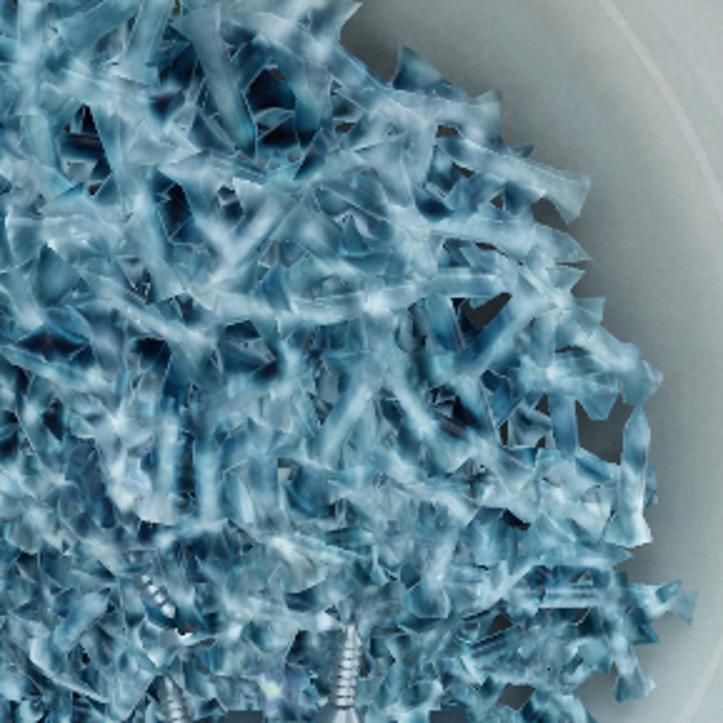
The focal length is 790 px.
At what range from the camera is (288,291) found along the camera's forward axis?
6.7 centimetres

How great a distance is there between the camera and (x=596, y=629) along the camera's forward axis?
7.9 cm

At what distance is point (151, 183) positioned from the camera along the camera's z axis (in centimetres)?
6.4

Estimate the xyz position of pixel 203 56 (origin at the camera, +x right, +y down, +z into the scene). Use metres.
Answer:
(-0.013, -0.025, 0.061)

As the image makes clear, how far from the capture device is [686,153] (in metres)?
0.057

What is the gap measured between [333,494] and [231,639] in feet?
0.066

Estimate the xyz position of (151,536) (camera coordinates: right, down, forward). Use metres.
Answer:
(-0.020, 0.017, 0.073)

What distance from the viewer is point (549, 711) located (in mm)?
83

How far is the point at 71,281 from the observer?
2.62 inches

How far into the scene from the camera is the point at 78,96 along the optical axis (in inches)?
2.40

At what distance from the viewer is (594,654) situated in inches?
3.09

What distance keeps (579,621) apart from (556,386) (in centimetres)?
3.1

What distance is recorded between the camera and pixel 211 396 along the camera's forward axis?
0.069 metres

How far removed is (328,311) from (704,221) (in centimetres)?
3.2

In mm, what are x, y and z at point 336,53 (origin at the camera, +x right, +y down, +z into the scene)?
(-2, -25, 61)
